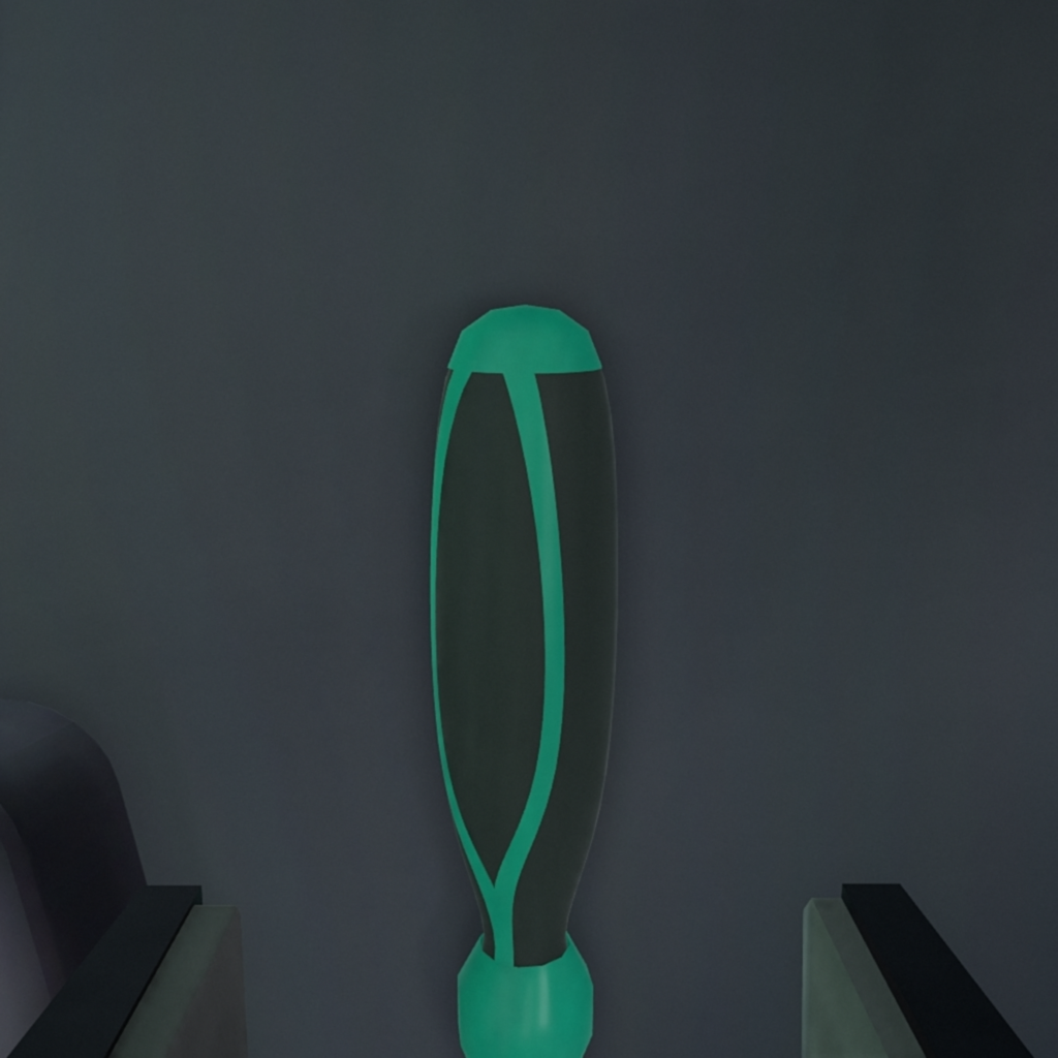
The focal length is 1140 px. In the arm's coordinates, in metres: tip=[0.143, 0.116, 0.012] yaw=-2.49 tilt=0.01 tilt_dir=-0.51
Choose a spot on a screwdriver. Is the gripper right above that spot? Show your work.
Screwdriver: pixel (514, 631)
Spot straight below the gripper: (525, 775)
Gap right in the picture ≈ -0.001 m
Gap up in the picture ≈ 0.016 m
Picture right, in the arm's axes = (cos(yaw), sin(yaw)) = (cos(-2.49), sin(-2.49)) = (-0.795, -0.606)
Picture up, in the arm's axes = (-sin(yaw), cos(yaw)) = (0.606, -0.795)
Move = gap right × picture right + gap up × picture up = -0.001 × (-0.795, -0.606) + 0.016 × (0.606, -0.795) = (0.010, -0.012) m
Goal = tip + move = (0.143, 0.116) + (0.010, -0.012) = (0.153, 0.104) m
Length of the move = √(0.010² + (-0.012)²) = 0.016 m
Lined up (within 0.02 m)? 0.016 < 0.02, so yes
